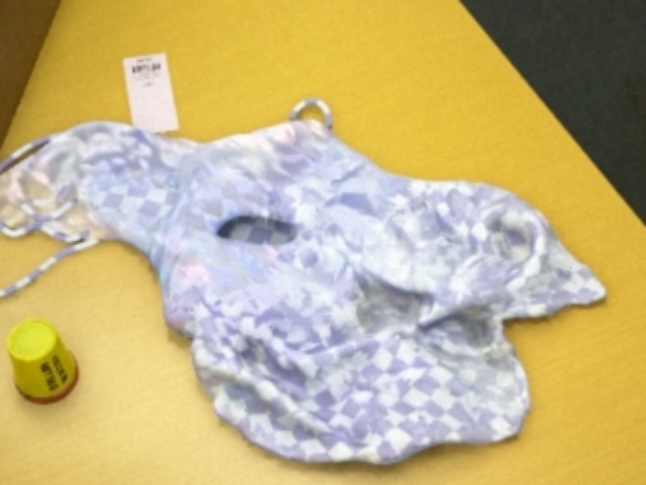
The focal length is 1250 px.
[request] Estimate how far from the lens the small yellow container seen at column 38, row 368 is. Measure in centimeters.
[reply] Roughly 94.1 cm from the viewpoint.
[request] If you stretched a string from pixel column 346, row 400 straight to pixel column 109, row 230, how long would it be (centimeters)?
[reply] About 26.6 cm, straight-line.
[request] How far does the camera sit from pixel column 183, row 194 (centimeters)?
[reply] Around 106.2 cm.
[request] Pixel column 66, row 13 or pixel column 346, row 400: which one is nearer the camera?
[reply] That would be pixel column 346, row 400.
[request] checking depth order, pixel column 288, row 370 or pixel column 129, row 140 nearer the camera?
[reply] It looks like pixel column 288, row 370 is nearer.
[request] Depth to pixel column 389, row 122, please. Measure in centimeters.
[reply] I'd estimate 113.6 cm.
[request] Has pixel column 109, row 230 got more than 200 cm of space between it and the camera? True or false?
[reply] False.
